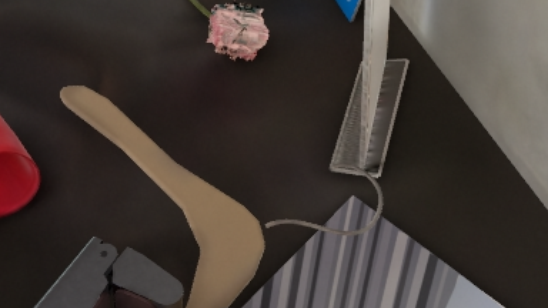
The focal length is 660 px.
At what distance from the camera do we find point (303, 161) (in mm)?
629

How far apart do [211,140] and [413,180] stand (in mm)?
199

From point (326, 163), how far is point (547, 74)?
0.212 m

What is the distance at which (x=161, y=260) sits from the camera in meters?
0.575

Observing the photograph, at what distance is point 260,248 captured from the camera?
1.578ft

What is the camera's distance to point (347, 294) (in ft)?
1.744

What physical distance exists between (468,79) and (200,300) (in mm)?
346

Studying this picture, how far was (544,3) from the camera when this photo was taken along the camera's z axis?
1.597 feet

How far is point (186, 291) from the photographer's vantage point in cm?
55.4

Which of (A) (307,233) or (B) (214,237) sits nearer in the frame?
(B) (214,237)

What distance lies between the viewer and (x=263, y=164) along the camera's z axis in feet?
2.070

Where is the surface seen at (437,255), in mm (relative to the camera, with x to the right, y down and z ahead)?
(138, 86, 556)

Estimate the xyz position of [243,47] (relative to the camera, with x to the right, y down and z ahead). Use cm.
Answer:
(-3.2, -11.2, 69.5)

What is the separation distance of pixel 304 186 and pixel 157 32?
11.03 inches

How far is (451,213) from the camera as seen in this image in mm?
581

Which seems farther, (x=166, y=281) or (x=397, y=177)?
(x=397, y=177)

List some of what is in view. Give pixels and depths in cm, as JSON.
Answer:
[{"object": "display stand", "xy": [356, 147], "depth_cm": 62.9}, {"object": "pink artificial flower", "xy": [237, 34], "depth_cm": 68.5}]

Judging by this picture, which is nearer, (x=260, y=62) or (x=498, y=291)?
(x=498, y=291)
